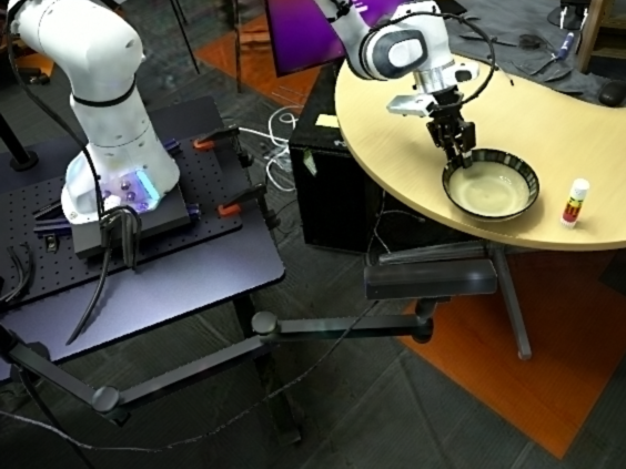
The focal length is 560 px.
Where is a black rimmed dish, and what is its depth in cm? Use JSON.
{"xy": [488, 187], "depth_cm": 121.3}
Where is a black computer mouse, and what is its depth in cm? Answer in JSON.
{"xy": [617, 91], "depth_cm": 139.6}
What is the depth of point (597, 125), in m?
1.358
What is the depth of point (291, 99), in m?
2.661
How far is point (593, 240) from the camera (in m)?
1.123
